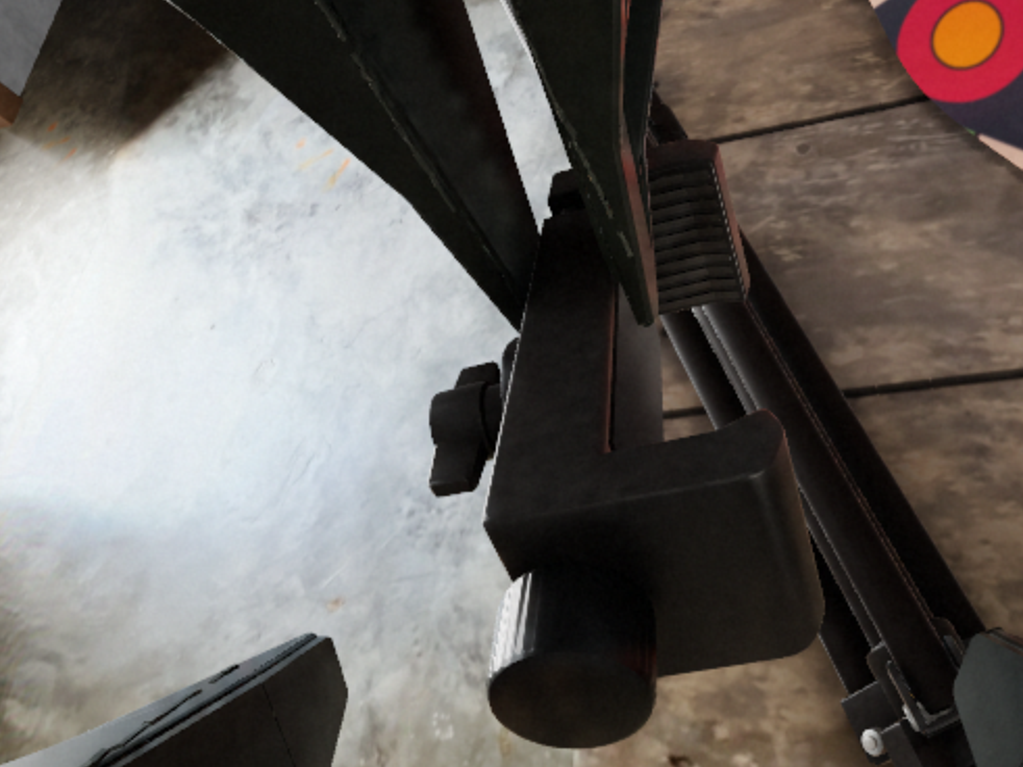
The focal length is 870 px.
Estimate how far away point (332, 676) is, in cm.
9.8
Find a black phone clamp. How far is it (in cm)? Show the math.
Location: (574, 511)
Opposite edges: (493, 461), (789, 454)
Size in pixels = sqrt((789 - 493)^2 + (461 - 454)^2) = 296 px
True size ≈ 3.3 cm
Depth = focal length * true size / size in pixels = 870 * 3.3 / 296 = 9.7 cm
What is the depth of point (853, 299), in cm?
36.3
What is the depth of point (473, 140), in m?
0.127
